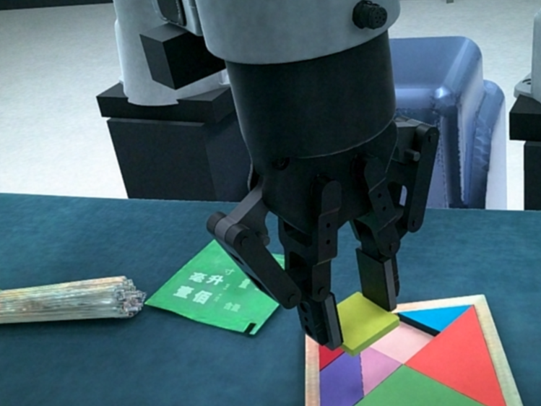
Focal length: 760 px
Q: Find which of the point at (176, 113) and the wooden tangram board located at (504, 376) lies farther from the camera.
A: the point at (176, 113)
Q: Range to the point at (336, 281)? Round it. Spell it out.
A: fifty-five centimetres
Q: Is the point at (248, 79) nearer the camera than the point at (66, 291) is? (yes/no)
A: yes
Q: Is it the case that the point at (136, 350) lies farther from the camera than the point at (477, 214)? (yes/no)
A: no
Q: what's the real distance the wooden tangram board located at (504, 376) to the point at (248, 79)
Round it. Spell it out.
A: twenty-three centimetres
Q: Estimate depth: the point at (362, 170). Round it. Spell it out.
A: thirty-seven centimetres
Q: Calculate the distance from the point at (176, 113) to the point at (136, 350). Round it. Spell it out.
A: forty-three centimetres
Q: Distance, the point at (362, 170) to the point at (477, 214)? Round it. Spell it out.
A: twenty-seven centimetres
